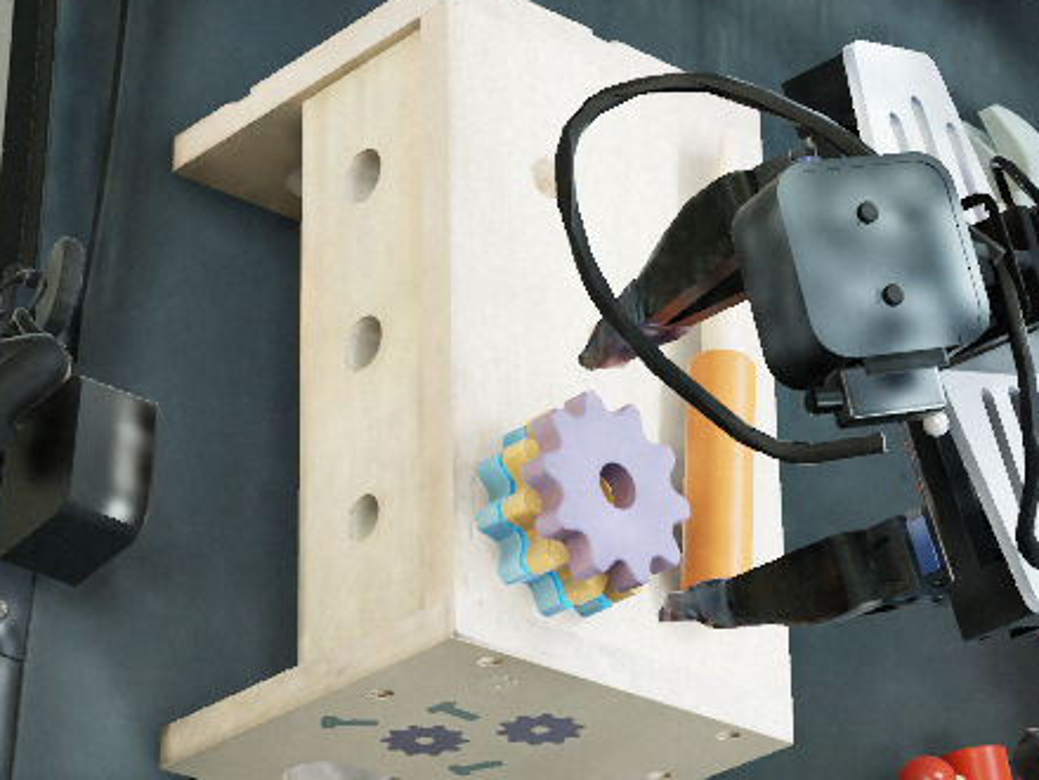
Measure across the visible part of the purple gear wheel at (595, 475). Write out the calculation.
Actual size ≈ 5.3 cm
Edge pixels: (558, 409), (652, 574)
Apparent size = √((652 − 558)² + (574 − 409)²) = 190 px
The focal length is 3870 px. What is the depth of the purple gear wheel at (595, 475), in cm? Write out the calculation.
Distance = focal length × actual size / apparent size = 3870 × 5.3 / 190 = 108.0 cm
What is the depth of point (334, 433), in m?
1.084
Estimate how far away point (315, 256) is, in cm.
111.7
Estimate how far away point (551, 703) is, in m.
1.053
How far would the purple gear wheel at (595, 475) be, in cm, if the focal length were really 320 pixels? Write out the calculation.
Distance = focal length × actual size / apparent size = 320 × 5.3 / 190 = 8.9 cm
